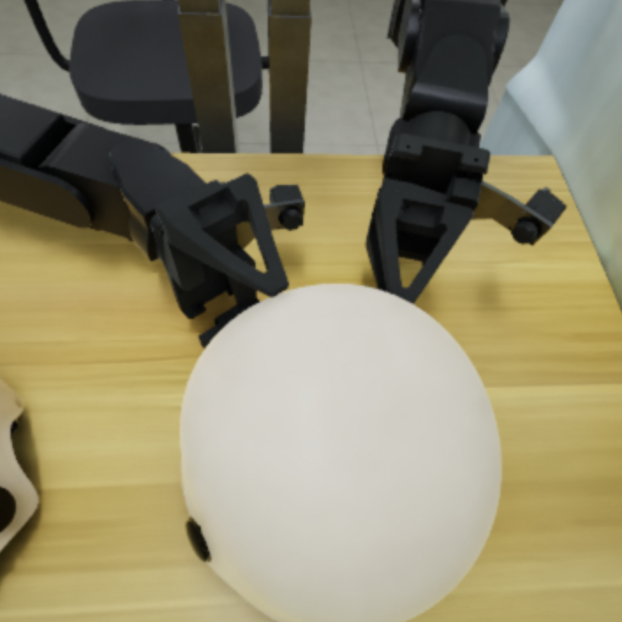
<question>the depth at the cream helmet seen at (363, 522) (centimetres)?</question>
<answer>Roughly 16.5 cm.</answer>
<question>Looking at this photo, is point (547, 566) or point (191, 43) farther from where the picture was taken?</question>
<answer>Point (191, 43).</answer>
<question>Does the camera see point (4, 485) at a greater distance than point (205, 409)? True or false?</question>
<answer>True.</answer>
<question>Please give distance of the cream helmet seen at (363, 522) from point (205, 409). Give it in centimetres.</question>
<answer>Roughly 10.0 cm.</answer>
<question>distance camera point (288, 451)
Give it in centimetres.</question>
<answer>Roughly 17.3 cm.</answer>
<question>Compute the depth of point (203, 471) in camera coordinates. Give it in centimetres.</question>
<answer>Roughly 18.9 cm.</answer>
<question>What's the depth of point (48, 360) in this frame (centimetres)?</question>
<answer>Roughly 34.8 cm.</answer>
